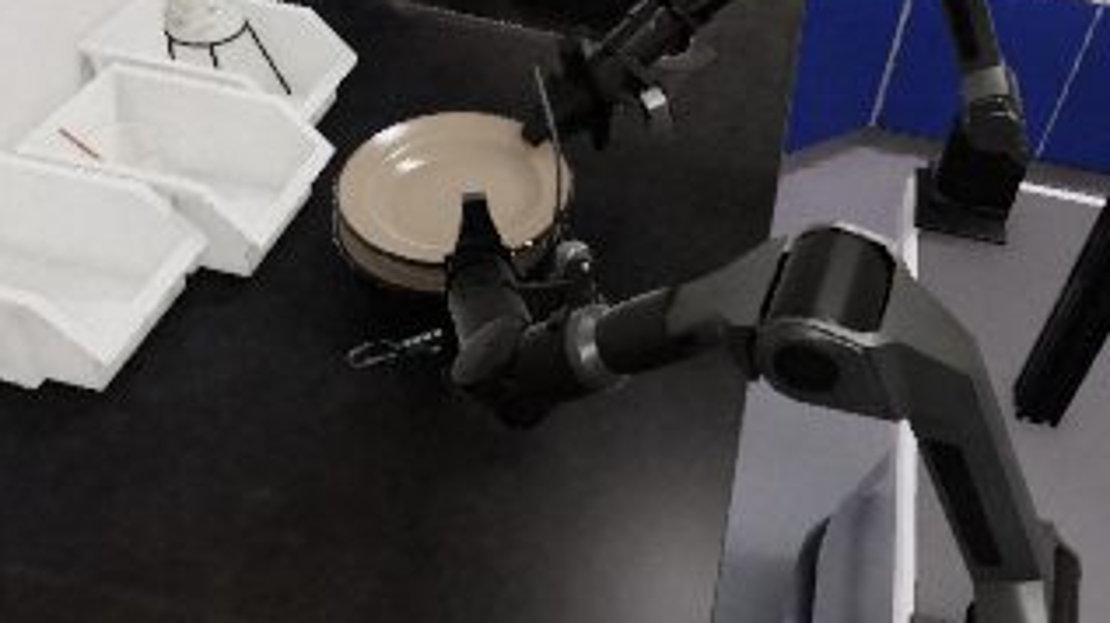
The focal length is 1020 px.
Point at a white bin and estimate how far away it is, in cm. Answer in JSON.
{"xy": [236, 173], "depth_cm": 111.1}
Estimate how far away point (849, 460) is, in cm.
187.1
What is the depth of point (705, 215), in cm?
115.7
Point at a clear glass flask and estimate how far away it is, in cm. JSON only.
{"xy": [190, 15], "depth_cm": 108.3}
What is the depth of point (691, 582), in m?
0.812
